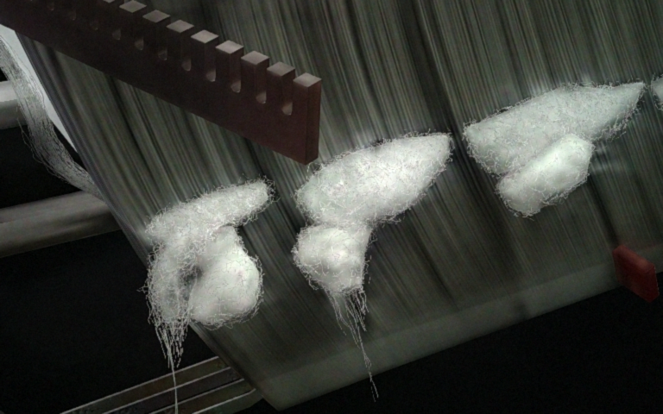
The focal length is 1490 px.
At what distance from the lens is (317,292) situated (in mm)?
713

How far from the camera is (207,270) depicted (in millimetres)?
646

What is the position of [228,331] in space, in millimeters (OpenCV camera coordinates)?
(-48, 58, 691)

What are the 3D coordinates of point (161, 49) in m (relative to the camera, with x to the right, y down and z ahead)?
(-0.058, -0.053, 0.507)

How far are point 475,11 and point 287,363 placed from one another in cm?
19.0

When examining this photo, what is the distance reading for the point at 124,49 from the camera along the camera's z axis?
51.6 cm

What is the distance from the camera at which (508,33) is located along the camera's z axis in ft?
2.315

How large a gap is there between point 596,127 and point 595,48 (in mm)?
39

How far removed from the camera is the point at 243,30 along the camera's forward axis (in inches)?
24.29

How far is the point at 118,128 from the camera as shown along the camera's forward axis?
606mm

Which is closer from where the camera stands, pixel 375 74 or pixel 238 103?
pixel 238 103

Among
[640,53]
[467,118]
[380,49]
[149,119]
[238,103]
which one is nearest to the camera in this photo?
[238,103]

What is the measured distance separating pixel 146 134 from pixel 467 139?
6.81 inches

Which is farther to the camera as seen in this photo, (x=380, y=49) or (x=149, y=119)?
(x=380, y=49)

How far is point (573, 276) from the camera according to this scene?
0.817 metres

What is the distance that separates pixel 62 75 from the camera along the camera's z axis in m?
0.579

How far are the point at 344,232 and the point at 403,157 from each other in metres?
0.047
